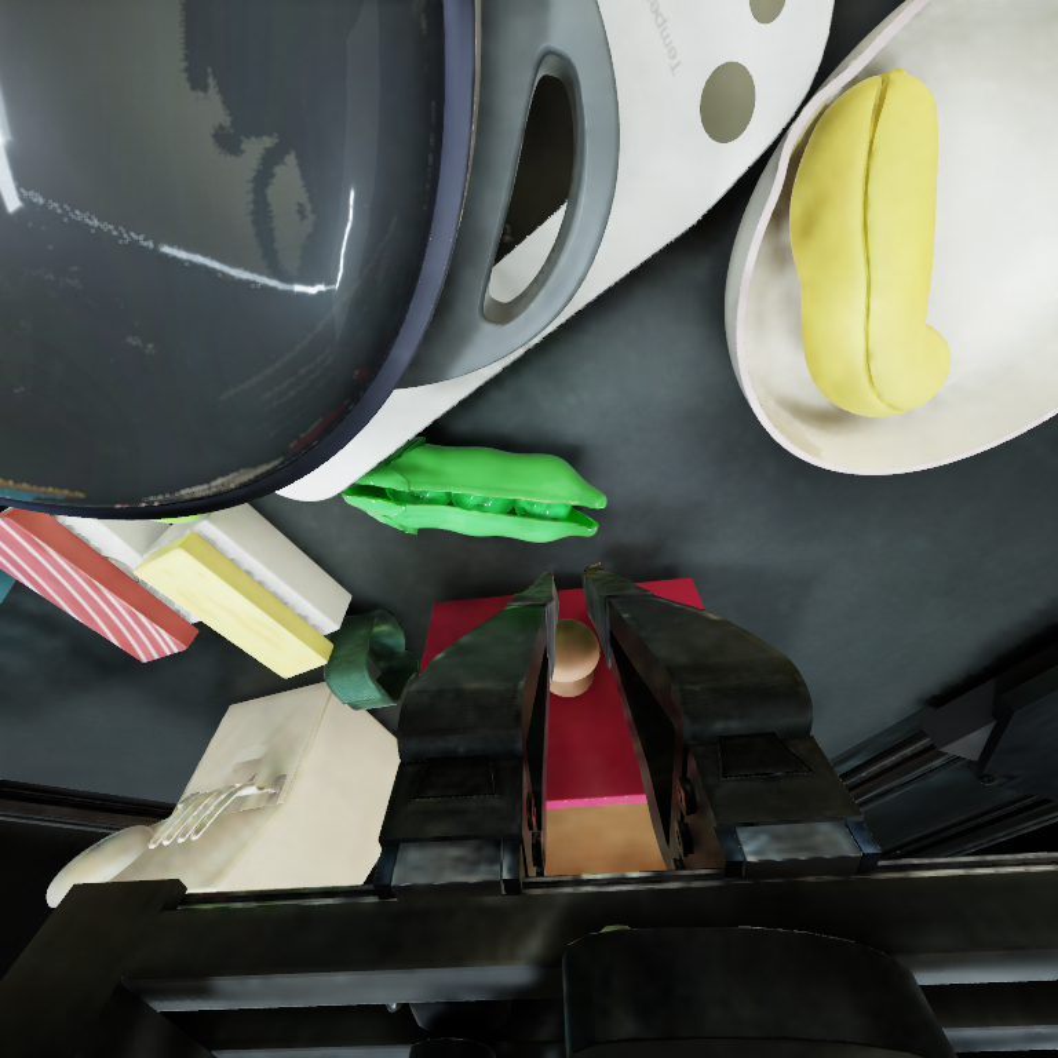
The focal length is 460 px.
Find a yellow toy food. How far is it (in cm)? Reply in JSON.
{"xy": [882, 178], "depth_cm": 9.9}
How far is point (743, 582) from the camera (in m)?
0.223
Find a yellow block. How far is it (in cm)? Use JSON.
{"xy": [283, 641], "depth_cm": 19.3}
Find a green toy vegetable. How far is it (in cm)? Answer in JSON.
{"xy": [460, 515], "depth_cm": 16.3}
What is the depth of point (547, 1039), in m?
0.063
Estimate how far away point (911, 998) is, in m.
0.040
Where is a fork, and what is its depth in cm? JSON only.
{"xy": [215, 794], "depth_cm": 18.1}
